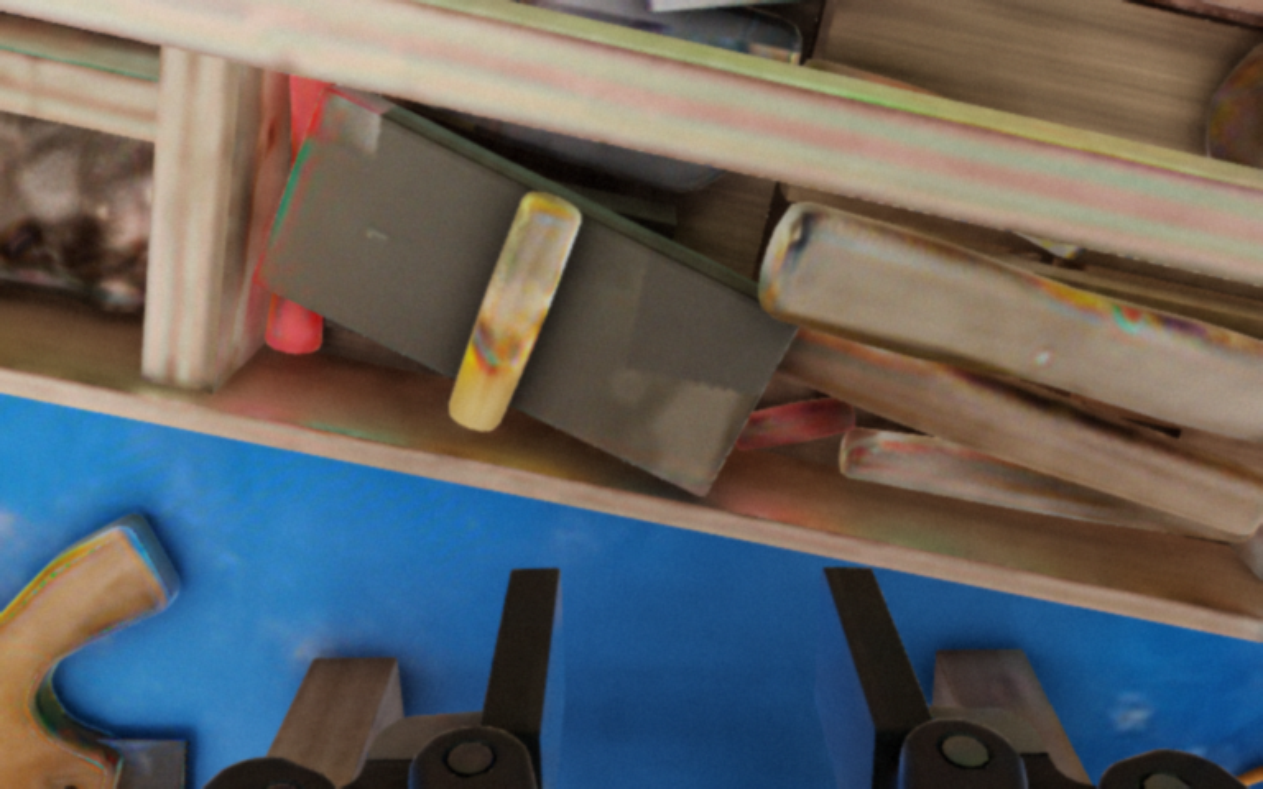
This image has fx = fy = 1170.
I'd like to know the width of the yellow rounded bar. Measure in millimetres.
18
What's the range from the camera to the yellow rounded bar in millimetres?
317
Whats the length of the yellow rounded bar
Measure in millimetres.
72
